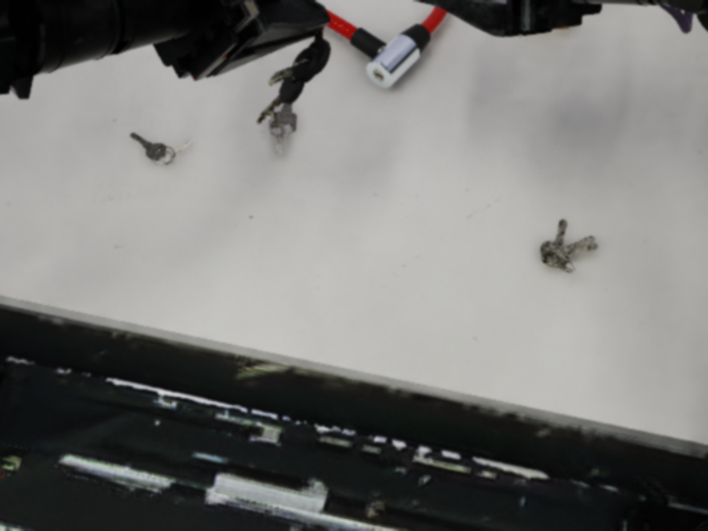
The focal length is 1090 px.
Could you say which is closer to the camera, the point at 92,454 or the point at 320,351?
the point at 92,454

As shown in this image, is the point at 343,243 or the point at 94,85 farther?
the point at 94,85

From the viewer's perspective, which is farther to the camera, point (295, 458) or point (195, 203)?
point (195, 203)

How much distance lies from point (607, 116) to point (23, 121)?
46.5cm

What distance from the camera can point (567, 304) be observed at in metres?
0.776

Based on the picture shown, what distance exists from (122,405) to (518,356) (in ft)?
0.881

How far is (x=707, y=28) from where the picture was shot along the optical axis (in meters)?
0.582

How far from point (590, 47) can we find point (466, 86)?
0.119 metres

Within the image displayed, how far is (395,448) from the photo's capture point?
0.706 m

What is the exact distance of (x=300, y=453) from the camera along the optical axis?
0.701 m

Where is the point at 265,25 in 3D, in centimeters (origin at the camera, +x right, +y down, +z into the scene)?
(-5.2, -14.0, 63.8)

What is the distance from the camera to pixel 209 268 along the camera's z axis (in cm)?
78.3

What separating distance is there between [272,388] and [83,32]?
28.0 centimetres

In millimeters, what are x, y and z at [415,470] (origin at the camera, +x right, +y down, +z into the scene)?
(39, 131, 697)

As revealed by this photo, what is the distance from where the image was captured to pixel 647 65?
0.916m

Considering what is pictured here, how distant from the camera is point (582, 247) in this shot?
0.796 meters

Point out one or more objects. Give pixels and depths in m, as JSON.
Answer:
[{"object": "small silver keys", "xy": [150, 153], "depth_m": 0.837}, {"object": "black headed keys", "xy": [311, 60], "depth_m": 0.693}, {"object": "red cable lock", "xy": [396, 59], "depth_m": 0.876}]

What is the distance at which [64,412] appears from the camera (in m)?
0.713
